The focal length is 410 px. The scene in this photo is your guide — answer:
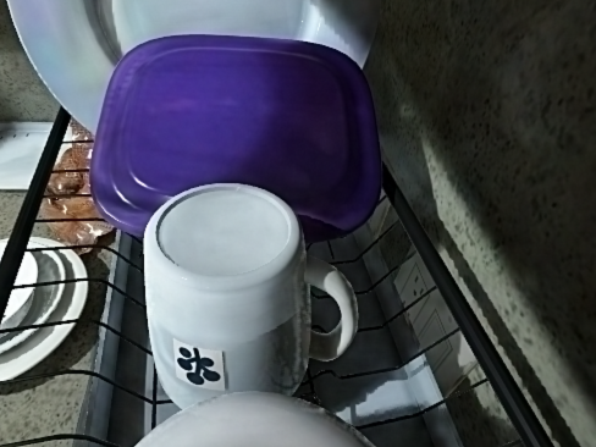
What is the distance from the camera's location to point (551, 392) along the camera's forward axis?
23.6 centimetres

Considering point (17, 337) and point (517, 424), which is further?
point (17, 337)

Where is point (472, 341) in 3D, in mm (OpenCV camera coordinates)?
(84, 57, 214)

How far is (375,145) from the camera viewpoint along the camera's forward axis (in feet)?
0.90

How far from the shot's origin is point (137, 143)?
0.25 m

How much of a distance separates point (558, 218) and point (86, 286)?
53.3cm

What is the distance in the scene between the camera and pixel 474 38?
0.935 feet

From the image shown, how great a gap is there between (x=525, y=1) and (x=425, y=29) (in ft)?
0.40

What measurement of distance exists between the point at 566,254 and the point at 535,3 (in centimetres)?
13.8

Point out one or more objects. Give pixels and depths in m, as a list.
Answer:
- white mug (219, 343): 0.169 m

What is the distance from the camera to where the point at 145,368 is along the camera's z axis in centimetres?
25.1

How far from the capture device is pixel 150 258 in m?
0.16

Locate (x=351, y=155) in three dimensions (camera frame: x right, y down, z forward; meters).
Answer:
(0.033, -0.044, 0.263)

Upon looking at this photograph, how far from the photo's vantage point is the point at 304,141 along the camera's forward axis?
0.26 m

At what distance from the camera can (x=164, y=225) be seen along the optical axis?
0.591 feet

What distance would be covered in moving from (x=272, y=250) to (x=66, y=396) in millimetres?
452

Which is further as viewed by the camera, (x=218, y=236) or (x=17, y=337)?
(x=17, y=337)

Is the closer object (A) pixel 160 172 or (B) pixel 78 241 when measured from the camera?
(A) pixel 160 172
